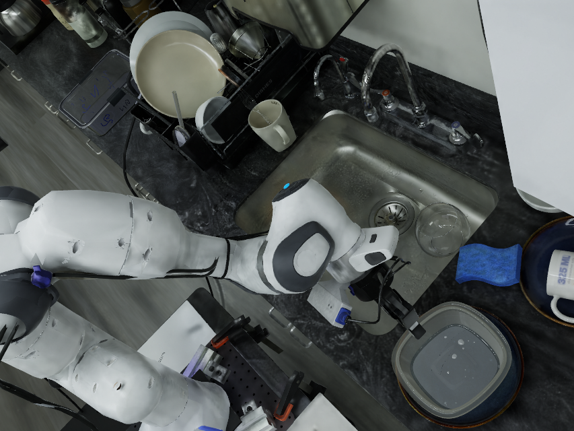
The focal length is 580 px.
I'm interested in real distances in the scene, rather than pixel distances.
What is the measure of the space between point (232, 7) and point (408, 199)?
610 mm

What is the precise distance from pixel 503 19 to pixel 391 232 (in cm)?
50.1

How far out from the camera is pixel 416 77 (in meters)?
1.314

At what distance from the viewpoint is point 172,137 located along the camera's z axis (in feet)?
4.849

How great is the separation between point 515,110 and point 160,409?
0.832 metres

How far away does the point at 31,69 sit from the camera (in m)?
2.248

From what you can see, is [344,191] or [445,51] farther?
[344,191]

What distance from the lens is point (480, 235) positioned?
1.139m

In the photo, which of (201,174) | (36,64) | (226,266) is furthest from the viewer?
(36,64)

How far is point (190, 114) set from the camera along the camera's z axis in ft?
4.847

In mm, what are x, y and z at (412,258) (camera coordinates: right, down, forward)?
(291, 99, 1342)

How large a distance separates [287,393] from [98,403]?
426 mm

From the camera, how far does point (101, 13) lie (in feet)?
6.324

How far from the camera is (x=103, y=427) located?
1.426 meters

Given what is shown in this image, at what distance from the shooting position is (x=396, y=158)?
56.86 inches

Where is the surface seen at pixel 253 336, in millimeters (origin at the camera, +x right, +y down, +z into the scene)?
(-83, 298, 1437)

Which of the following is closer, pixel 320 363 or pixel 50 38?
pixel 320 363
